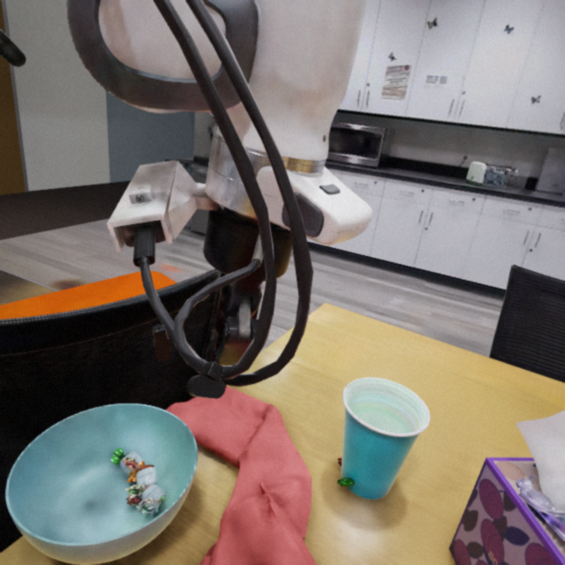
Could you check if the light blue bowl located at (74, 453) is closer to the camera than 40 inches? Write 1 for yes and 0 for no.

1

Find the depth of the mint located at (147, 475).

17.4 inches

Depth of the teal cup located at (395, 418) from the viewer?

19.3 inches

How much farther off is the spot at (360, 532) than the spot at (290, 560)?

2.8 inches

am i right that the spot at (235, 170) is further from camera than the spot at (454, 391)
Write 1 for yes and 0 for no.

0

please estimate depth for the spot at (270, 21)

9.1 inches

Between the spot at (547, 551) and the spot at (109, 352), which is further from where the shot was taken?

the spot at (109, 352)

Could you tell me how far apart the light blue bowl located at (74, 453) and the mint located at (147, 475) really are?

3.4 inches

